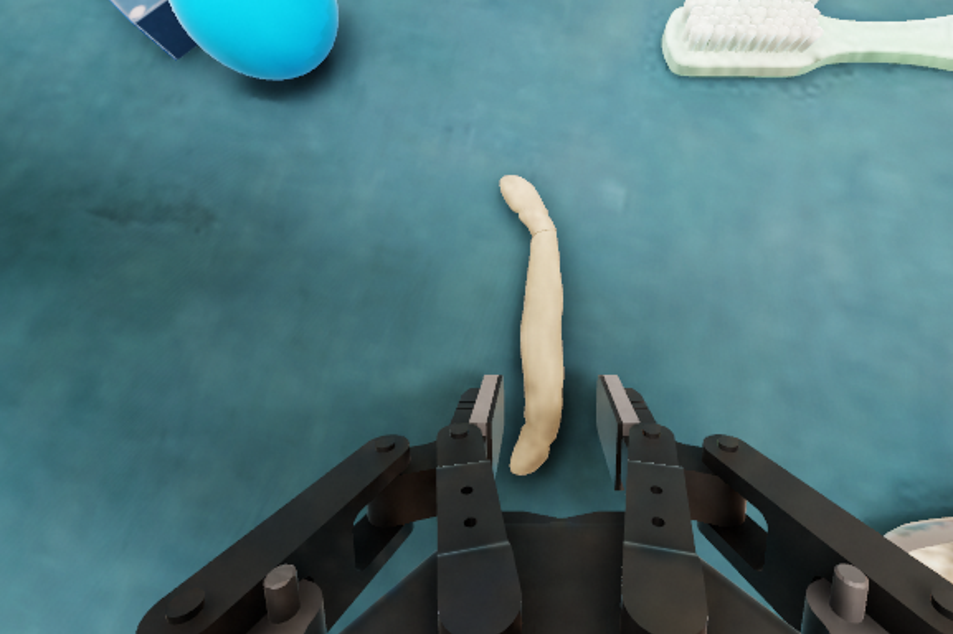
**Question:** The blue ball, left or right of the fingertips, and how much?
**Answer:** Left by 11.7 cm

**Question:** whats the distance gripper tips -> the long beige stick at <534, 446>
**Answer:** 2.1 cm

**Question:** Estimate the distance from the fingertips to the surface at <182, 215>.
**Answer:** 18.9 cm

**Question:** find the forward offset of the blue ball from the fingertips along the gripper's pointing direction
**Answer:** 3.3 cm

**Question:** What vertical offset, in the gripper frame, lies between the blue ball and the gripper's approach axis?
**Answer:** Up by 14.5 cm

